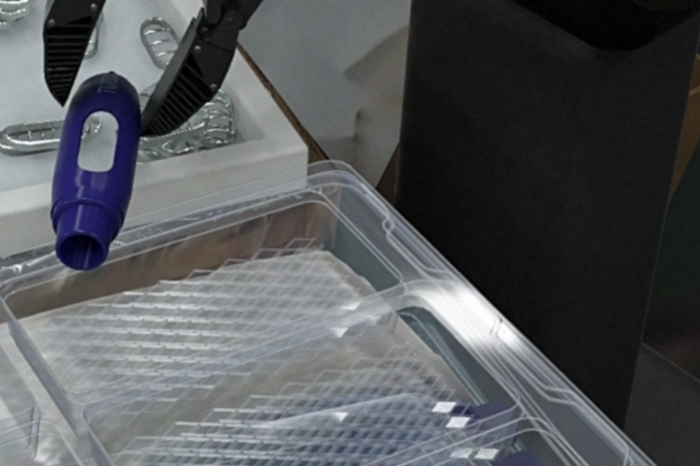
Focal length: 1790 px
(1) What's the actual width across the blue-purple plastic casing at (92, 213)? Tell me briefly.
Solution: Around 3.7 cm across.
